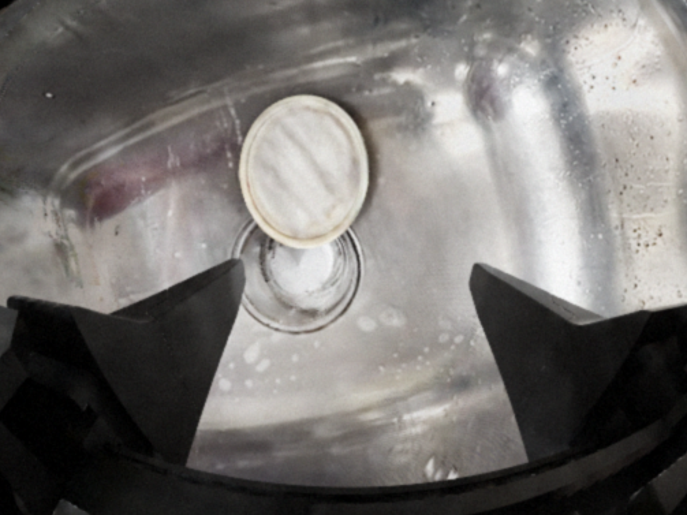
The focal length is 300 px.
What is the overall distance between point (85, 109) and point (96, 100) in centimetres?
1.3

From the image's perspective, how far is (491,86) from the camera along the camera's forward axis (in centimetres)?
18.7

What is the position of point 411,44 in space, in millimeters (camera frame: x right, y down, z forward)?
(49, -149, 173)

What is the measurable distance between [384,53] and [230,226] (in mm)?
163

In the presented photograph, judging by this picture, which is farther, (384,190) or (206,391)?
(384,190)

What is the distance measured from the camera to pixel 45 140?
0.421ft

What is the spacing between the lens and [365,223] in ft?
0.68

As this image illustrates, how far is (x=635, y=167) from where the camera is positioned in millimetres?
121

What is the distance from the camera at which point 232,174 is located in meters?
0.20

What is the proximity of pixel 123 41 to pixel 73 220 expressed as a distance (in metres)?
0.16

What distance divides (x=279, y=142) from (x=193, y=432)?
0.17 metres

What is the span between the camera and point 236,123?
0.19m

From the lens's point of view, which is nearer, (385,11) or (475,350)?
(385,11)

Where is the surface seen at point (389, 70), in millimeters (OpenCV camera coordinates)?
(33, -132, 185)

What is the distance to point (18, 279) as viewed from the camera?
0.14 m

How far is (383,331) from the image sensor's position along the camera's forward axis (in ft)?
0.69

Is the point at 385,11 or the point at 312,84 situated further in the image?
the point at 312,84
